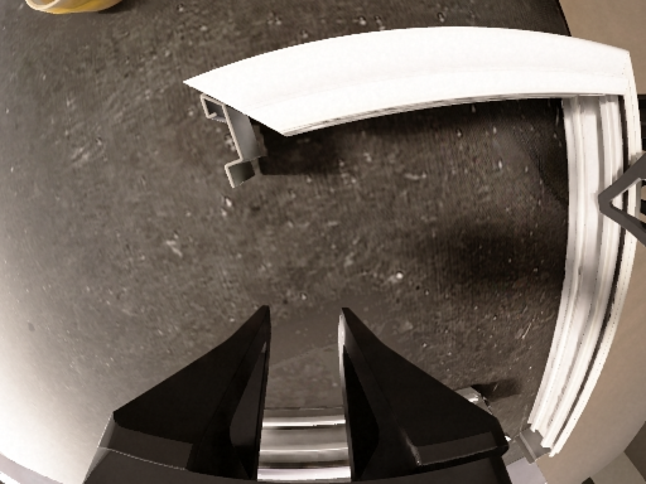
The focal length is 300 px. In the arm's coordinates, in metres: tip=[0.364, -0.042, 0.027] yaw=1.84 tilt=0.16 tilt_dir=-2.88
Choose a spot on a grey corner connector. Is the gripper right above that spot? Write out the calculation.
Grey corner connector: at (242, 167)
Where the gripper would land: (306, 239)
Error right in the picture ~ -0.036 m
Error up in the picture ~ 0.053 m
Picture right, in the arm's axes = (cos(yaw), sin(yaw)) = (cos(1.84), sin(1.84)) = (-0.266, 0.964)
Picture up, in the arm's axes = (-sin(yaw), cos(yaw)) = (-0.964, -0.266)
Move = error right * picture right + error up * picture up = -0.036 * (-0.266, 0.964) + 0.053 * (-0.964, -0.266) = (-0.042, -0.049) m
New position = tip + move = (0.364, -0.042) + (-0.042, -0.049) = (0.322, -0.091) m
Length of the move = sqrt((-0.042)**2 + (-0.049)**2) = 0.065 m
Lined up (within 0.02 m)? 0.065 >= 0.02, so no
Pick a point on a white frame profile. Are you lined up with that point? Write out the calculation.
White frame profile: at (416, 78)
Where the gripper would land: (306, 239)
Error right in the picture ~ 0.045 m
Error up in the picture ~ 0.099 m
Picture right, in the arm's axes = (cos(yaw), sin(yaw)) = (cos(1.84), sin(1.84)) = (-0.266, 0.964)
Picture up, in the arm's axes = (-sin(yaw), cos(yaw)) = (-0.964, -0.266)
Move = error right * picture right + error up * picture up = 0.045 * (-0.266, 0.964) + 0.099 * (-0.964, -0.266) = (-0.107, 0.017) m
New position = tip + move = (0.364, -0.042) + (-0.107, 0.017) = (0.257, -0.025) m
Length of the move = sqrt((-0.107)**2 + 0.017**2) = 0.108 m
Lined up (within 0.02 m)? 0.108 >= 0.02, so no
